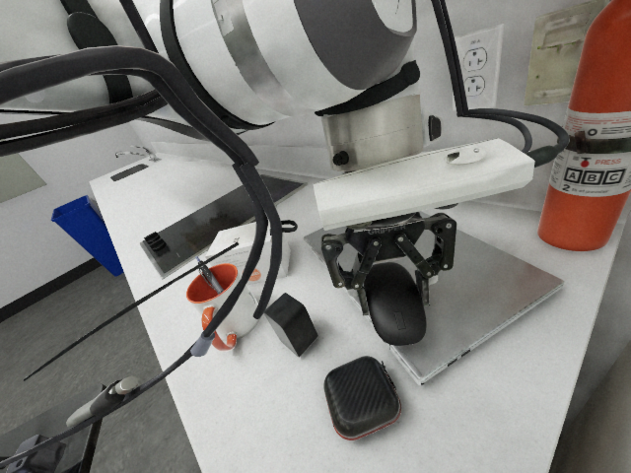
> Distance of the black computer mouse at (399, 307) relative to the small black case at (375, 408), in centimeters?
10.3
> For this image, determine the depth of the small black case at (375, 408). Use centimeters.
25.9
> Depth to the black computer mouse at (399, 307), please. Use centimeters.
29.0
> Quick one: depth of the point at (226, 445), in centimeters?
29.9
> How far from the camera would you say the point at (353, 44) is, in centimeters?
11.9
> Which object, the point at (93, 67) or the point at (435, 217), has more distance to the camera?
point at (435, 217)
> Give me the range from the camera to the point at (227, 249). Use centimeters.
12.1
